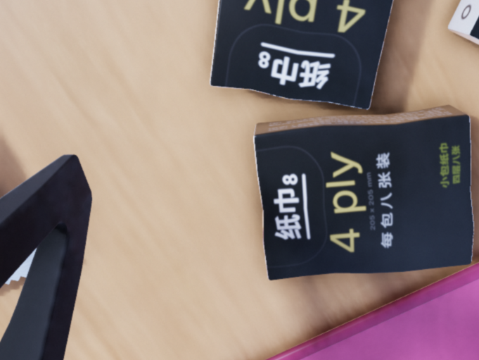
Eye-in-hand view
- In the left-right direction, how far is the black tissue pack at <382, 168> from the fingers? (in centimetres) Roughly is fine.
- 3 centimetres right
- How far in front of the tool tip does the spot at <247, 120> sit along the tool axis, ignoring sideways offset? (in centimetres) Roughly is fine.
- roughly 5 centimetres
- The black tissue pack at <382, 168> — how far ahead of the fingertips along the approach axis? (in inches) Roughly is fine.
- roughly 1 inch
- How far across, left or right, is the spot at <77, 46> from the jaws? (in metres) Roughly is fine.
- 0.06 metres left
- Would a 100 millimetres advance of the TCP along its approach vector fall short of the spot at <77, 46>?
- no
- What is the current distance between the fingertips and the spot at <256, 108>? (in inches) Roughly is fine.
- roughly 2 inches
